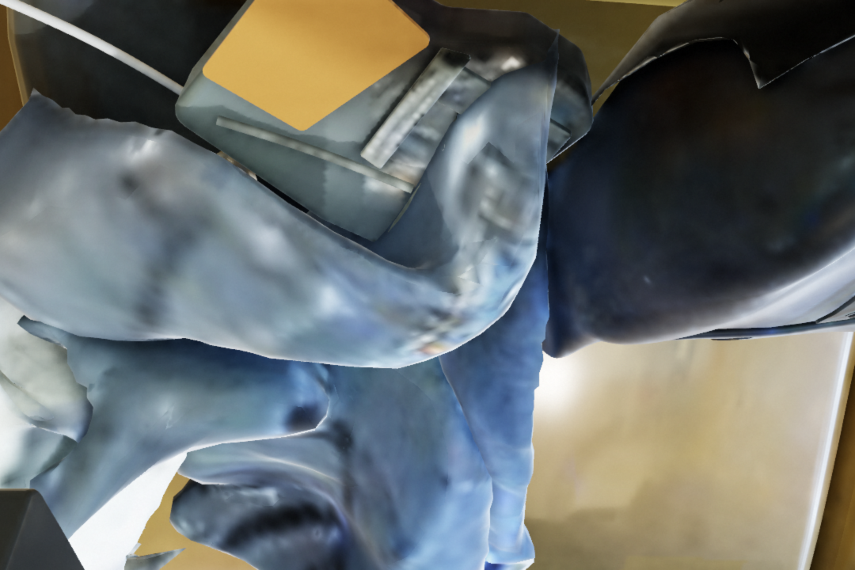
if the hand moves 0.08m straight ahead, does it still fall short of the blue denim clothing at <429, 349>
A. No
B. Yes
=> B
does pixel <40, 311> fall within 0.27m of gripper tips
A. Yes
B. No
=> B
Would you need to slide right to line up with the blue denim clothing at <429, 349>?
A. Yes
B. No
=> B
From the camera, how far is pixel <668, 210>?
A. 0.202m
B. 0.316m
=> B
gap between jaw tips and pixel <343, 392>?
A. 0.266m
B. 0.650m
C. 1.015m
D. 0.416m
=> D
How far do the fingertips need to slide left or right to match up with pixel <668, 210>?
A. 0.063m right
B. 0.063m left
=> A
